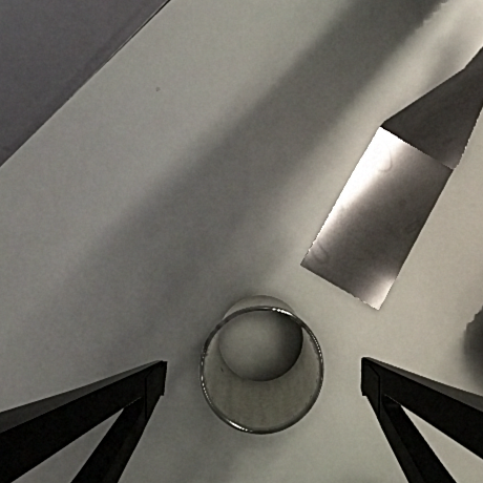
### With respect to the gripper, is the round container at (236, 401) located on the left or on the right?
left

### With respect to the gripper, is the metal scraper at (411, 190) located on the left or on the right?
right

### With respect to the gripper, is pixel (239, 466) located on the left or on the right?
left

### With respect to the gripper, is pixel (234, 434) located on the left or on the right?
left

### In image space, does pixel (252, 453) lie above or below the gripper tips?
below

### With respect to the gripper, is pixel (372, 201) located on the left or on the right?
right

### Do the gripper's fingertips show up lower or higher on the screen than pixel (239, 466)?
higher

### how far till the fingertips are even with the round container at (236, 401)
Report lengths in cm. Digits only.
2.5

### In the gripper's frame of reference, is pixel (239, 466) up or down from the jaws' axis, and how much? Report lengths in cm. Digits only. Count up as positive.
-10.2

